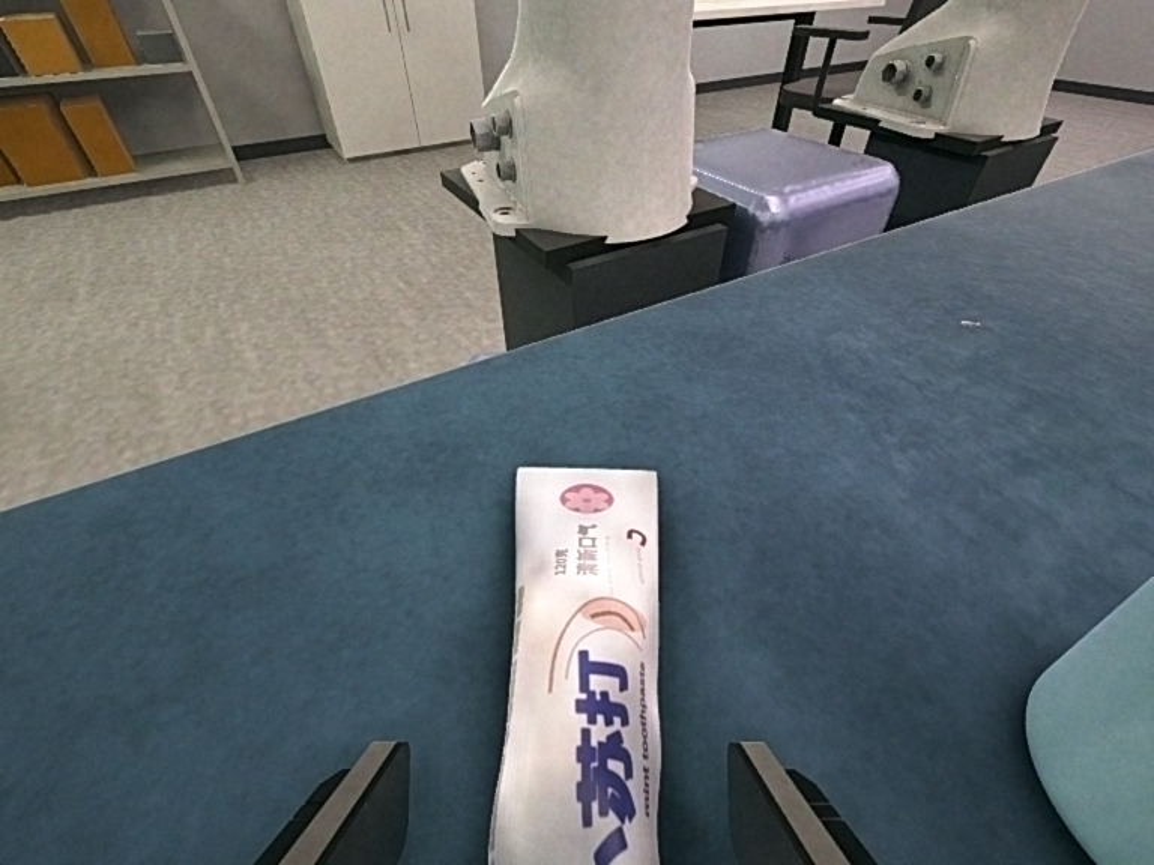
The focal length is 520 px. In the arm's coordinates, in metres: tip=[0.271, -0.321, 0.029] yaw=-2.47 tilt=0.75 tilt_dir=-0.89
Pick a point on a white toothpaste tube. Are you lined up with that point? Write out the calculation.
White toothpaste tube: at (571, 643)
Going straight down, the gripper lands at: (570, 813)
Offset right in the image: about 0.000 m
Offset up in the image: about 0.031 m
Image right, in the arm's axes = (cos(yaw), sin(yaw)) = (cos(-2.47), sin(-2.47)) = (-0.783, -0.622)
Image up, in the arm's axes = (-sin(yaw), cos(yaw)) = (0.622, -0.783)
Move = offset right * image right + offset up * image up = 0.000 * (-0.783, -0.622) + 0.031 * (0.622, -0.783) = (0.019, -0.024) m
Target = tip + move = (0.271, -0.321) + (0.019, -0.024) = (0.290, -0.345) m
Distance to move = sqrt(0.019^2 + (-0.024)^2) = 0.031 m
Lined up (within 0.02 m)? 0.031 >= 0.02, so no
